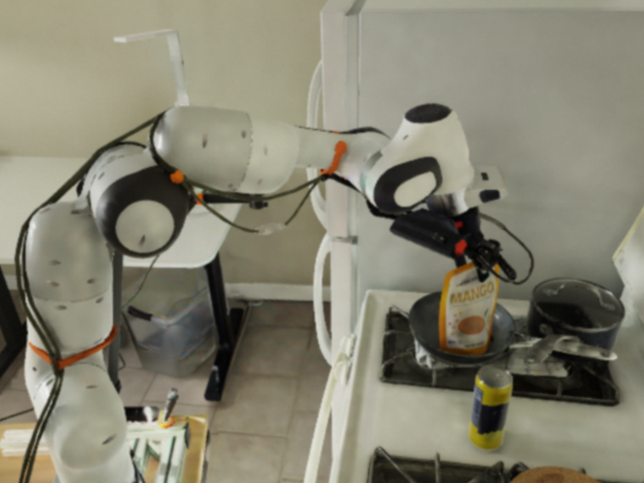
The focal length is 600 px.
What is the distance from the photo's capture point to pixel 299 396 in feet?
7.846

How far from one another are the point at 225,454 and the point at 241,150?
5.441 feet

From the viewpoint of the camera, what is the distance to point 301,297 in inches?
115.13

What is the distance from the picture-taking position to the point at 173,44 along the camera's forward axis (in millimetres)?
2041

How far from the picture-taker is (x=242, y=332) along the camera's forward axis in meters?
2.734

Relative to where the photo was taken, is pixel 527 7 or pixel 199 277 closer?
pixel 527 7

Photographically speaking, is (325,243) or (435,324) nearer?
(435,324)

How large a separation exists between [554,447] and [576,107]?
0.627 meters

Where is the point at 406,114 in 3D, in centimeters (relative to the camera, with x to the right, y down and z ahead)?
(12.8, -19.2, 91.7)

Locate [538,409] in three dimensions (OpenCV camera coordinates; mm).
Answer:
(394, 305, 1111)

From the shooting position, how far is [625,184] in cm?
123.3

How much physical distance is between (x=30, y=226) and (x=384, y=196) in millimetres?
486

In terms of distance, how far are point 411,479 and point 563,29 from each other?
32.53 inches

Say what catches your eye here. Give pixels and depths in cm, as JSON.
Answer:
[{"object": "dark grey frying pan", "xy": [429, 332], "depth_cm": 123.3}, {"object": "white refrigerator", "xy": [343, 94], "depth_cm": 122.7}, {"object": "desk lamp", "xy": [181, 76], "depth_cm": 209.5}, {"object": "fridge door", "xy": [349, 256], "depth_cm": 142.5}, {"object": "cookware", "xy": [586, 299], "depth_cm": 116.4}]

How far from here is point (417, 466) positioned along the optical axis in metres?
1.013

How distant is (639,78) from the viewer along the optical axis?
1125mm

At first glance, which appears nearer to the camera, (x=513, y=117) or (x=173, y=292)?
(x=513, y=117)

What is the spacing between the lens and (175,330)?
2.332m
